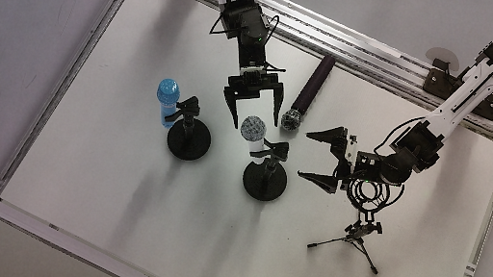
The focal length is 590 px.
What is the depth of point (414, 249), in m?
1.48
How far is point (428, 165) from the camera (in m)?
1.17
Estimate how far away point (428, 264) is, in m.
1.48
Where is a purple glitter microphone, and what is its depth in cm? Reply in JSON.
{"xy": [307, 97], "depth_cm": 153.4}
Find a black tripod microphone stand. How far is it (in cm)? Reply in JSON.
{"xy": [356, 236], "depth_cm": 137.5}
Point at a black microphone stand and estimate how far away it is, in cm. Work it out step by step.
Position in the image: (182, 135)
Opposite edges: (166, 137), (205, 124)
Size in pixels = √((205 − 166)² + (137 − 124)²) = 41 px
Actual size ≈ 10.3 cm
Depth = focal length × actual size ÷ size in pixels = 590 × 10.3 ÷ 41 = 148.2 cm
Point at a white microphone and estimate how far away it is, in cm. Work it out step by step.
Position in the image: (252, 134)
Opposite edges: (240, 133), (265, 133)
Size in pixels = 265 − 240 = 25 px
Actual size ≈ 4.8 cm
Depth = focal length × actual size ÷ size in pixels = 590 × 4.8 ÷ 25 = 113.3 cm
